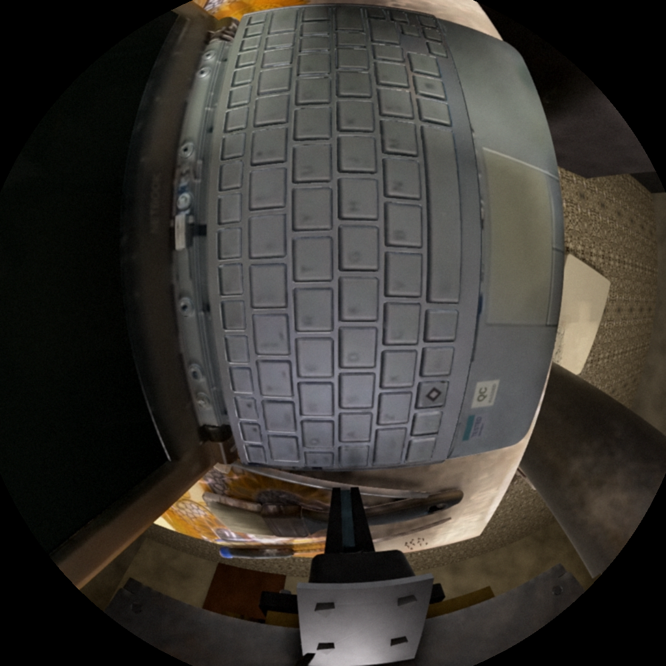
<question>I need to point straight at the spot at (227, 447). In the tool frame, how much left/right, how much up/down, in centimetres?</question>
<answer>You'd move 6.3cm to the left and 3.4cm up.</answer>
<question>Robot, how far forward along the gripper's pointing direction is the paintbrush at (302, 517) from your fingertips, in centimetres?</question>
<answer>Looks like 3.0cm.</answer>
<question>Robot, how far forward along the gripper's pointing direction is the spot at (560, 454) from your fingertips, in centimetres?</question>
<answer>Looks like 4.6cm.</answer>
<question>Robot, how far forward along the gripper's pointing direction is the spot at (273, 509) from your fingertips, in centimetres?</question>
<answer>Looks like 3.2cm.</answer>
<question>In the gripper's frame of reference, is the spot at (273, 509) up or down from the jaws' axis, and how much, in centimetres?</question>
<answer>Move the gripper 4.0cm down.</answer>
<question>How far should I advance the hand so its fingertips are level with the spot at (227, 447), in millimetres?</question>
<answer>That'd be 6mm.</answer>
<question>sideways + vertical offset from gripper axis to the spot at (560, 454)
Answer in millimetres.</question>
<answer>Move the gripper 235mm to the right and 40mm down.</answer>
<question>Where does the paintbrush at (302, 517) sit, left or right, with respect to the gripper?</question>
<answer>For the paintbrush at (302, 517), it's left.</answer>
